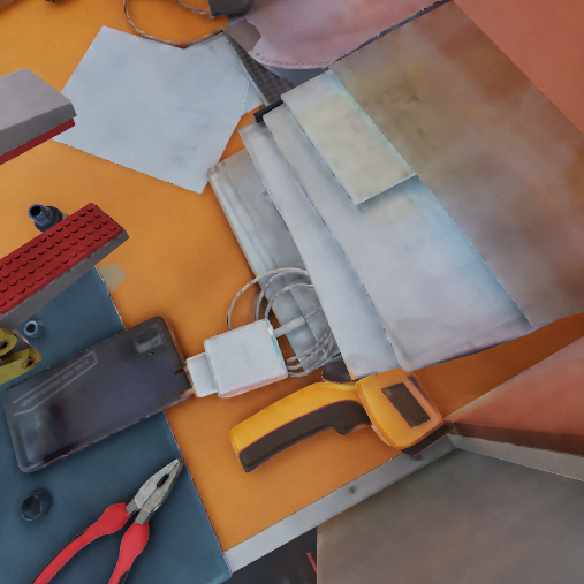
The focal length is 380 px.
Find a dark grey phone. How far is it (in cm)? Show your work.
Location: (57, 394)
Edge pixels: (10, 434), (180, 352)
Size in the image = √((180 − 10)² + (434 − 352)²) = 189 px
Actual size ≈ 16.2 cm
Depth = focal length × actual size ÷ size in the image = 380 × 16.2 ÷ 189 = 32.6 cm
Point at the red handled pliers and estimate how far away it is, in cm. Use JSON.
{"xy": [131, 544], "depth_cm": 28.4}
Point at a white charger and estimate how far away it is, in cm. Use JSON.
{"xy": [230, 370], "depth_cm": 29.3}
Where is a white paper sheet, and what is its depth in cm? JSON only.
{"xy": [143, 100], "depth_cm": 39.8}
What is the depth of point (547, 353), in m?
0.297
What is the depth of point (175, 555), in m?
0.293
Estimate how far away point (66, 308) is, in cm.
35.4
